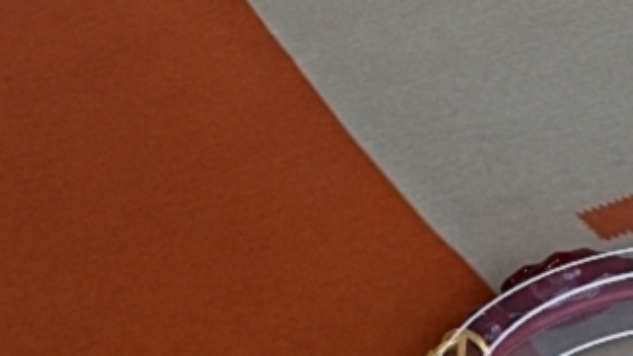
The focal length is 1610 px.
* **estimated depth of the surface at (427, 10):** 276 millimeters
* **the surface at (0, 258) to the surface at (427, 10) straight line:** 89 millimeters
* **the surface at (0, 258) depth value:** 225 millimeters
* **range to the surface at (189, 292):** 211 millimeters
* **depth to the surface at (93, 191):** 237 millimeters
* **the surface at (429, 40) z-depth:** 266 millimeters
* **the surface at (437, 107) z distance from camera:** 246 millimeters
